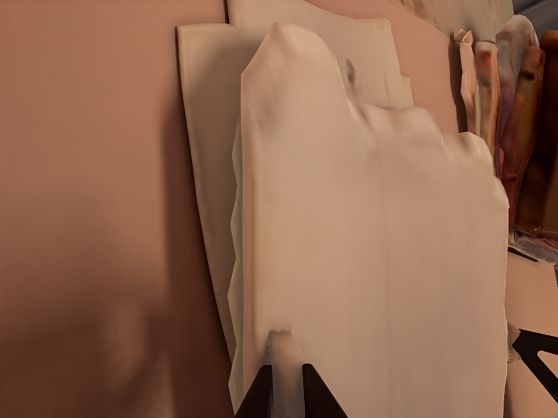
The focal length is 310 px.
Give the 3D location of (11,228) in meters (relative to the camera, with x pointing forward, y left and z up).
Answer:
(0.107, 0.091, -0.007)

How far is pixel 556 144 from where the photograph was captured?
320 millimetres

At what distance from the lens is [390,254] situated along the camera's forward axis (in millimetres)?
167

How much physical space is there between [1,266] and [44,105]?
2.34 inches

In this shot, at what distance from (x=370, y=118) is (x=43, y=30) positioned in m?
0.158

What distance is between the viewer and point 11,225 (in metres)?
0.107

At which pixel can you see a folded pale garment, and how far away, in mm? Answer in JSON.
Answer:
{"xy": [493, 104], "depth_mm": 362}

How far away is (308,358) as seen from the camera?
0.110 meters

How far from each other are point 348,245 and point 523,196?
0.305 meters

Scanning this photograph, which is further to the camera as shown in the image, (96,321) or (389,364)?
(389,364)

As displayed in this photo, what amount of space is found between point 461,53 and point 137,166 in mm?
405

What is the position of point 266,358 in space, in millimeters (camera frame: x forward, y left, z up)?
(99, 4, -47)

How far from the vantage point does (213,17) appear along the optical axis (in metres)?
0.172

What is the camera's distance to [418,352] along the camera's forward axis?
0.173 meters

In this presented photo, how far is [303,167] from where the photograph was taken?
117 mm

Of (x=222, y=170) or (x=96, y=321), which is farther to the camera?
(x=222, y=170)

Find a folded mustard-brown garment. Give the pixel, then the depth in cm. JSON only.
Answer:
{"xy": [528, 111], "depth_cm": 34.4}

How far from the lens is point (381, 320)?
0.506ft

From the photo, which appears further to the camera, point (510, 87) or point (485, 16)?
point (485, 16)
